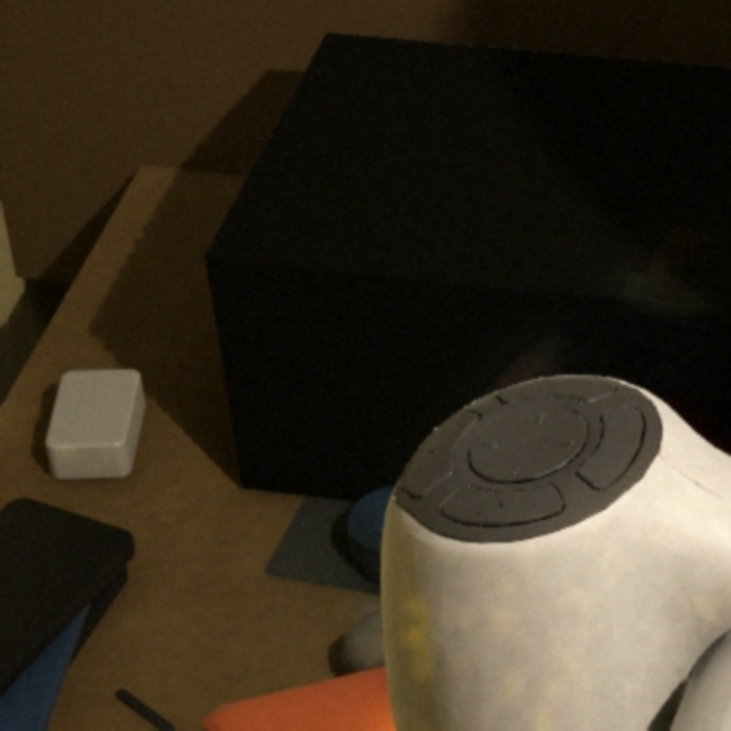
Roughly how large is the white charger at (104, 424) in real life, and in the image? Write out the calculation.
Real size: about 4.7 cm
Opposite edges: (49, 424), (142, 424)
Size in the image = 142 - 49 = 93 px
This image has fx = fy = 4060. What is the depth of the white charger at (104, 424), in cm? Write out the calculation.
Depth = focal length * real size / size in the image = 4060 * 4.7 / 93 = 205.2 cm
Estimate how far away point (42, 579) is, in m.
1.88
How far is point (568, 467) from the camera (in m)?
1.03
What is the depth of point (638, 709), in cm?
104.6
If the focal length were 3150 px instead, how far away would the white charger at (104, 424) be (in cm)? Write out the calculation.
Depth = focal length * real size / size in the image = 3150 * 4.7 / 93 = 159.2 cm
